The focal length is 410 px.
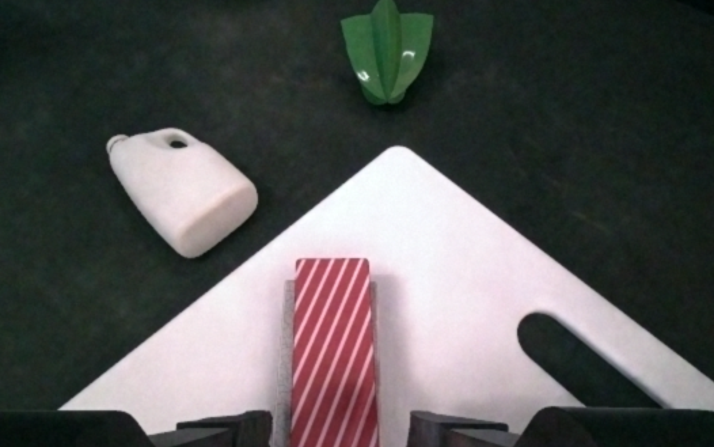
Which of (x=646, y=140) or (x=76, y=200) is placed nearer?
(x=76, y=200)

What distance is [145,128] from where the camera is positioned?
21.1cm

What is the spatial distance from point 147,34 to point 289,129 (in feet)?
0.386

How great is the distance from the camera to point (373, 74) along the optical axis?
8.17 inches

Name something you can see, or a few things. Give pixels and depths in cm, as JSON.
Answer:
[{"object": "white container", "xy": [175, 204], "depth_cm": 15.7}]

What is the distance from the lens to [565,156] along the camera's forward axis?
0.216 meters

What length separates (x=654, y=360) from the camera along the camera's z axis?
0.525 feet

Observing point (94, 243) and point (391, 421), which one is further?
point (94, 243)

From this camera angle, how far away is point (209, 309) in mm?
159

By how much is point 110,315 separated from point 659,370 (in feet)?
0.707

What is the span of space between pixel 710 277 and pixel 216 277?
0.214 metres

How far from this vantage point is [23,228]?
178mm

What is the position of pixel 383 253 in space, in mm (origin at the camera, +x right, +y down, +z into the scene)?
(11, 13, 176)

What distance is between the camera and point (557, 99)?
9.31 inches

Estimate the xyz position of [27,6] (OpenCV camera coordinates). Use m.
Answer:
(-0.211, -0.138, 0.256)

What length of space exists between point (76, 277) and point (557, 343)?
0.662 ft

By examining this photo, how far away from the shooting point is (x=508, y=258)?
0.178 m

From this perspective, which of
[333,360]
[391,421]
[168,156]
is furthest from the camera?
[168,156]
